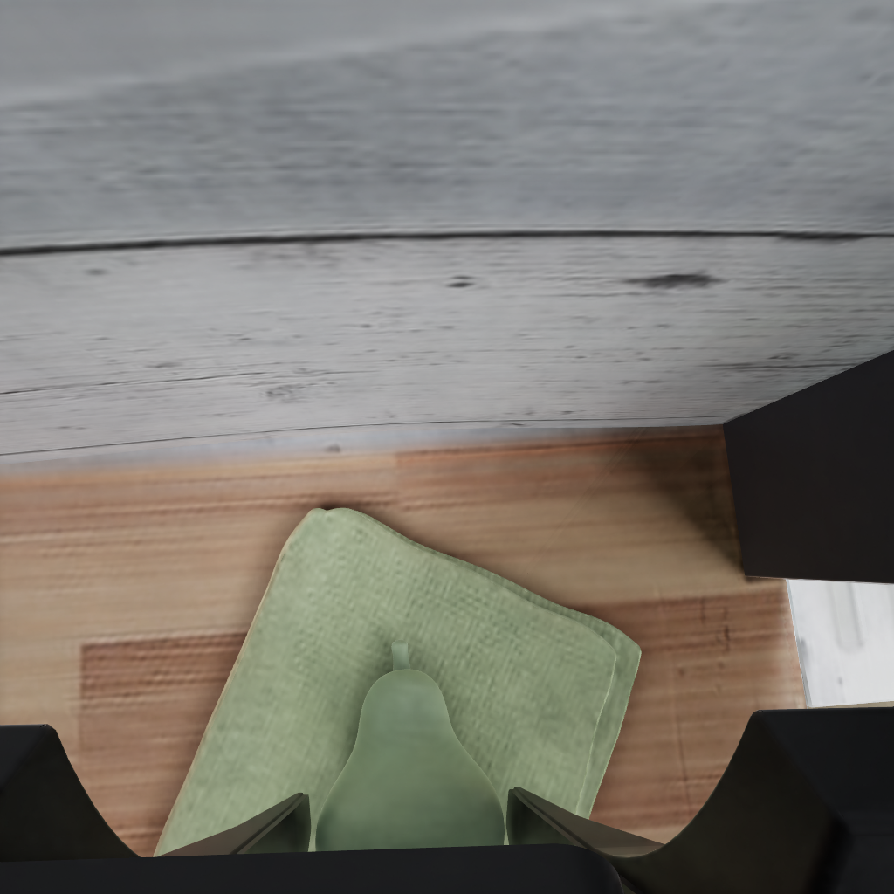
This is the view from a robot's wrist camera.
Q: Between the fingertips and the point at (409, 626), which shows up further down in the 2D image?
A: the fingertips
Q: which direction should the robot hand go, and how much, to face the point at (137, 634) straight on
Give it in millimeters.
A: left 75, up 17
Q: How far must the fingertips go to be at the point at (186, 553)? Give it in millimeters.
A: 91
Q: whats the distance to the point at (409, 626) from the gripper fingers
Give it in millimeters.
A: 43
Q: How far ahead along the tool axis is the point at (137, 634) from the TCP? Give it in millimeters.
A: 44
